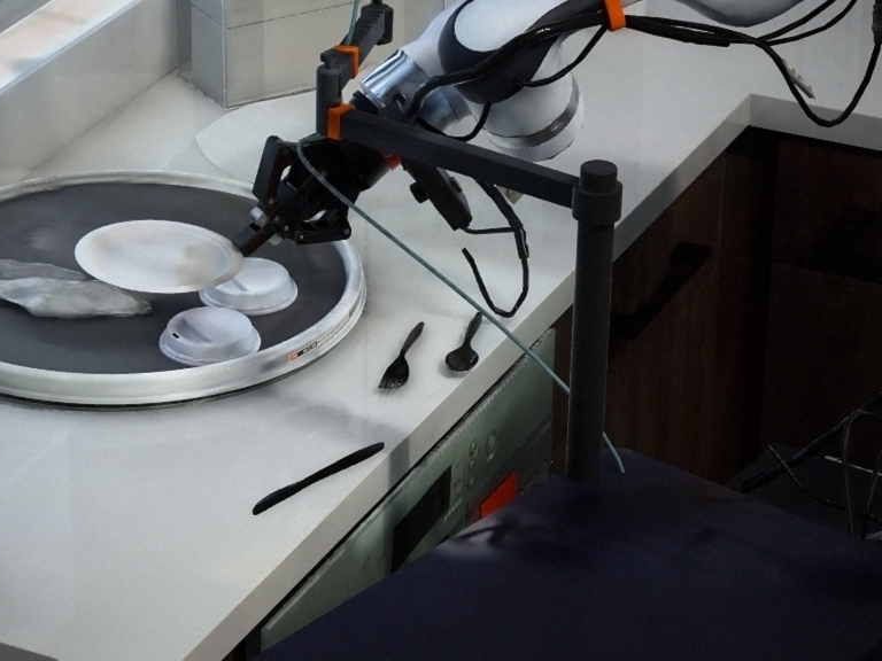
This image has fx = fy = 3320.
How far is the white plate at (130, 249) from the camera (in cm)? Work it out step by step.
Real span ~ 15.2 cm
Edges: (75, 257), (243, 257)
Span in the image = 243 - 75 = 168 px
Depth = focal length * real span / span in the image = 3320 * 15.2 / 168 = 300.4 cm
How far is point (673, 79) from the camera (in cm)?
361.0
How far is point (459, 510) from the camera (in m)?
3.077
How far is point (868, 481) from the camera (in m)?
2.993
